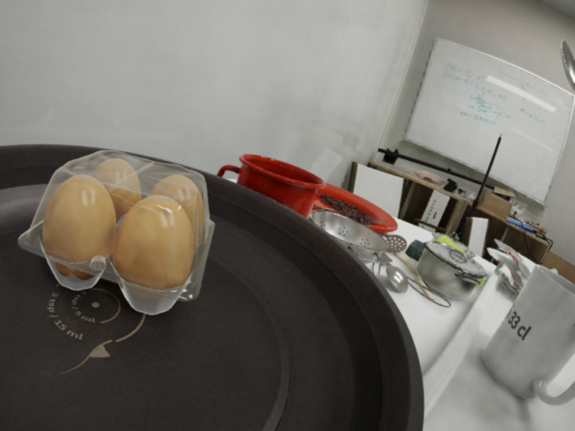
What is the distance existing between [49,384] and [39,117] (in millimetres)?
375

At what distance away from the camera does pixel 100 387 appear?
3.72 inches

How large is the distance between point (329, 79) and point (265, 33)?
0.43 metres

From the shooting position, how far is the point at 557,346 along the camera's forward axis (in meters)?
0.14

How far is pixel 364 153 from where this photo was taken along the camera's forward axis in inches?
71.21

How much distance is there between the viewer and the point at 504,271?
1.254 feet

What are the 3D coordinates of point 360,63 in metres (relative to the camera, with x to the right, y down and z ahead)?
(0.318, -0.664, 1.135)

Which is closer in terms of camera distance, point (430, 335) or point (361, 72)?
point (430, 335)

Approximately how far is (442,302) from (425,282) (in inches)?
1.88

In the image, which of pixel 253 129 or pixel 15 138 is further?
pixel 253 129

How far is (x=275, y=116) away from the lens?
2.602ft

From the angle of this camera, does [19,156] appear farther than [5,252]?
Yes

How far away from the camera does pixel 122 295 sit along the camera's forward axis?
0.15 metres

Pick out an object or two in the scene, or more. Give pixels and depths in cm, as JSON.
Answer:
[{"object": "egg pack", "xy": [153, 258], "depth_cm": 12.7}, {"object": "small steel ladle", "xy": [394, 274], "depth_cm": 30.1}, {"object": "white printed mug", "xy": [536, 346], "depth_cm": 15.3}, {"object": "white red striped towel", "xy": [513, 280], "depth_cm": 39.3}]

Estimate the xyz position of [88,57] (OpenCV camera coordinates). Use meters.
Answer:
(-0.283, -0.224, 0.309)

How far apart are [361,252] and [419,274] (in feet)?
0.45

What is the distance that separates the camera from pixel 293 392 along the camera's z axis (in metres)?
0.13

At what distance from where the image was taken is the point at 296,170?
0.33 meters
